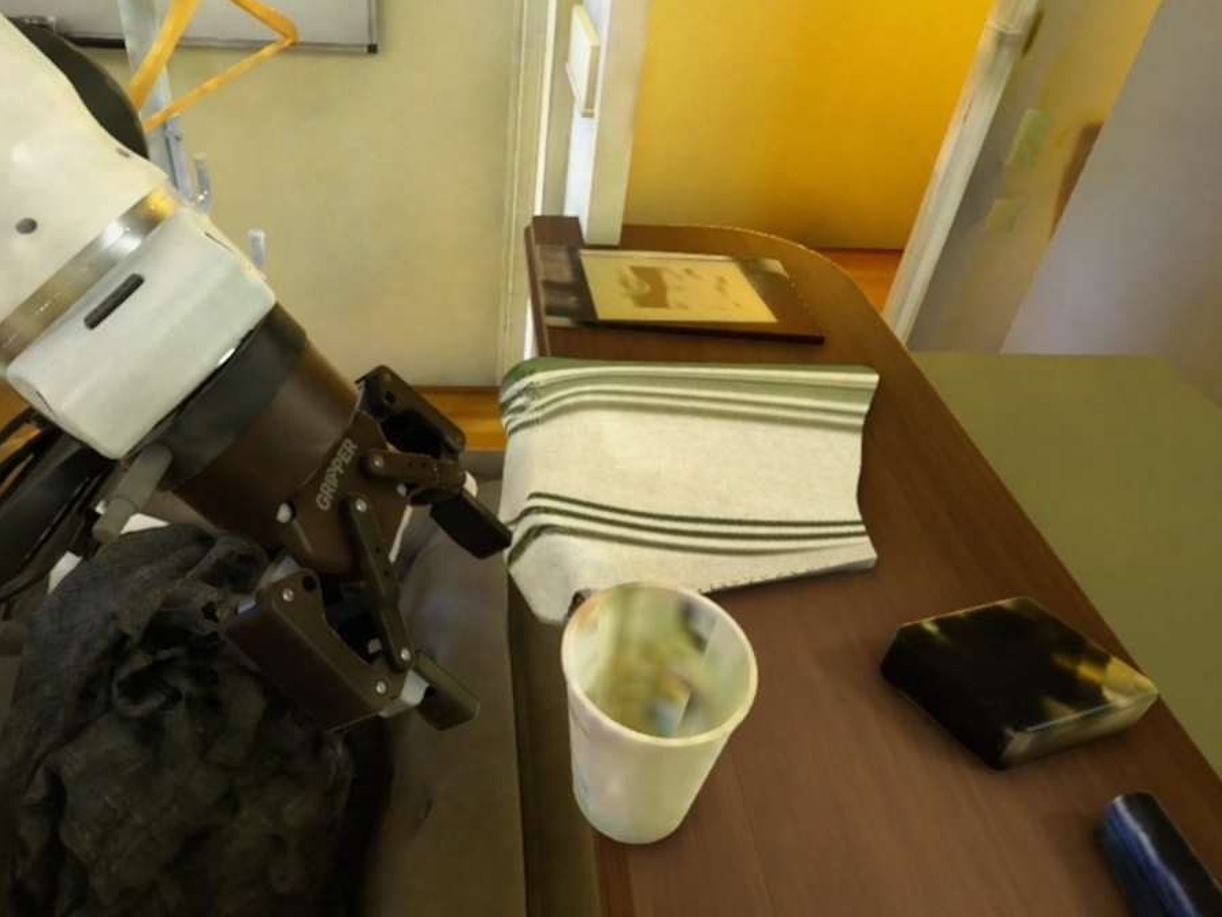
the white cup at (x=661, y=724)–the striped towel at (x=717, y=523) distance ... 6.7 inches.
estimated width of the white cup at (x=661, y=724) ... 3.2 inches.
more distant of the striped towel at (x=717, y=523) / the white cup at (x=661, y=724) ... The striped towel.
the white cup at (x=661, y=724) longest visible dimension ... 4.8 inches.
